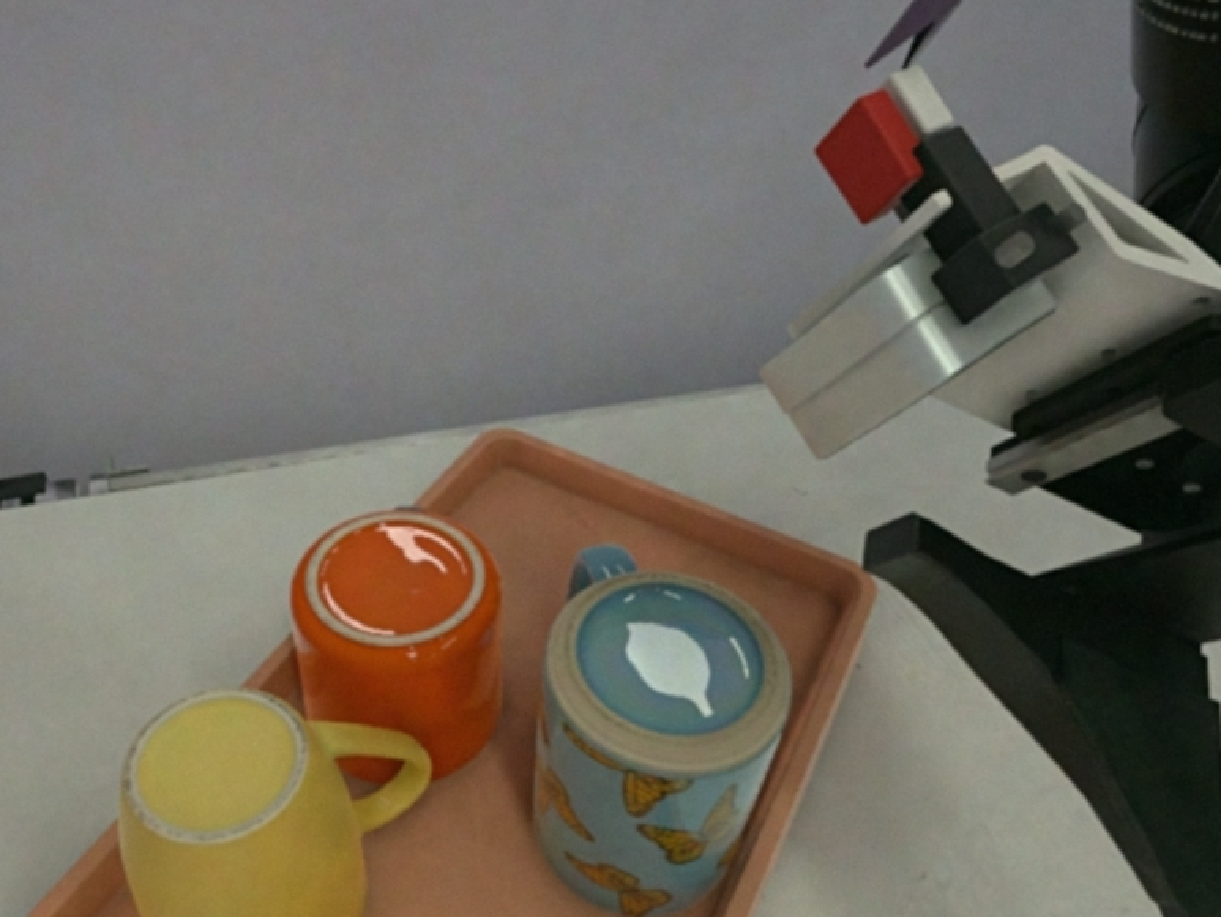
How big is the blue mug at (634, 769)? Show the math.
True span ≈ 13.6 cm
Edges: (588, 904), (701, 579)
Span in pixels = √((701 − 588)² + (904 − 579)²) = 344 px
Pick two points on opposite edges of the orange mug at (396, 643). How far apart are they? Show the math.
True span ≈ 8.2 cm
Edges: (294, 643), (501, 643)
Span in pixels = 501 − 294 = 207 px
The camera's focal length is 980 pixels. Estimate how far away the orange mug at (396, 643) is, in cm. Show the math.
Depth = focal length × true span / span in pixels = 980 × 8.2 / 207 = 38.8 cm
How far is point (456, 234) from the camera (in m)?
0.584
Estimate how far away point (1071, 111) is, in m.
0.657
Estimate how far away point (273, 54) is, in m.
0.486
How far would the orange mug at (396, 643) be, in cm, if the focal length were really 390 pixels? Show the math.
Depth = focal length × true span / span in pixels = 390 × 8.2 / 207 = 15.4 cm
